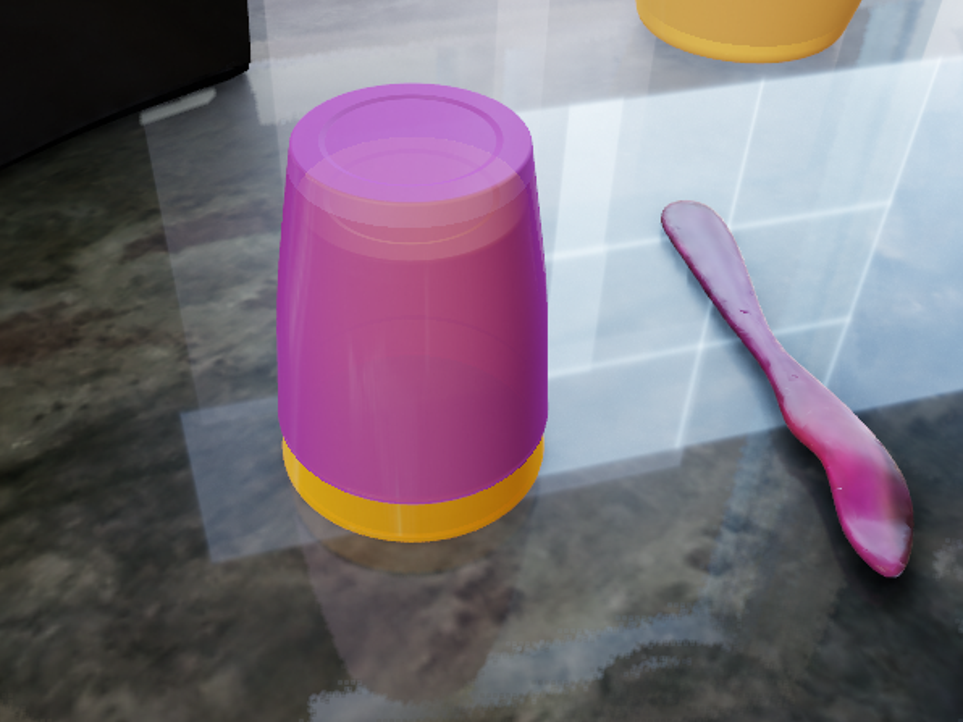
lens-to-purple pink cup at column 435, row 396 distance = 0.23 meters
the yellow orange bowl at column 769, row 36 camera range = 0.46 meters
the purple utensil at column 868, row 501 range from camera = 0.27 meters
